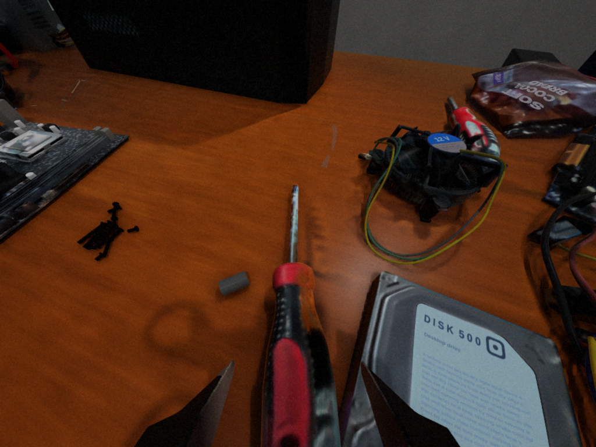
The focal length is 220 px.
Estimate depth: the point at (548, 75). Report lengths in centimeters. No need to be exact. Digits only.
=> 32
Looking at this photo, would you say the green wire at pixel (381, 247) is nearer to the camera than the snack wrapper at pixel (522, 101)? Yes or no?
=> yes
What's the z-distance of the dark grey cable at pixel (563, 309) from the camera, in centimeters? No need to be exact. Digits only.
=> 15
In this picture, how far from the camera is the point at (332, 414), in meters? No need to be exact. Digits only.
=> 0.10
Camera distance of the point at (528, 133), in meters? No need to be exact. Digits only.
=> 0.29
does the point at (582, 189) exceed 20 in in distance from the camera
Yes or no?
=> no
